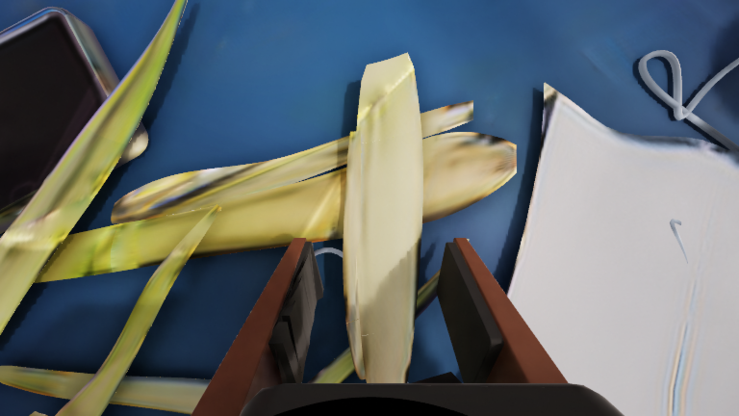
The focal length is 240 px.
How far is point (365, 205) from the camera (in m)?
0.096
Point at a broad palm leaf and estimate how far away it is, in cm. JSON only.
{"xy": [17, 250], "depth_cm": 9.7}
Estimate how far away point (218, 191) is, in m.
0.101
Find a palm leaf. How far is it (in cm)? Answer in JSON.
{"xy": [378, 151], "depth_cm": 9.8}
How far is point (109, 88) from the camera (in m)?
0.105
